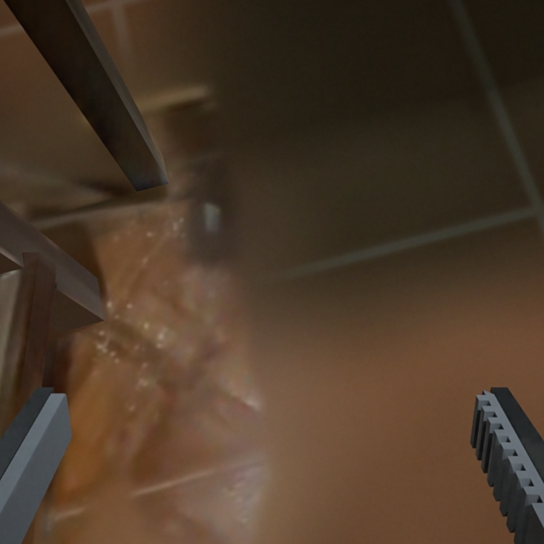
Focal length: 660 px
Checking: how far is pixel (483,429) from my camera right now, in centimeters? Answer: It's 13.3 cm away.
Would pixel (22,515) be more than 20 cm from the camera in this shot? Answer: No.
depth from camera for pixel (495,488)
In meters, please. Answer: Approximately 0.125 m.
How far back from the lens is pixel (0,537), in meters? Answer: 0.107 m or so.
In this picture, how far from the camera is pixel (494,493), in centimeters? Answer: I'd estimate 12.6 cm.
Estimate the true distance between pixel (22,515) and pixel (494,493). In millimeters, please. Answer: Looks like 87 mm.
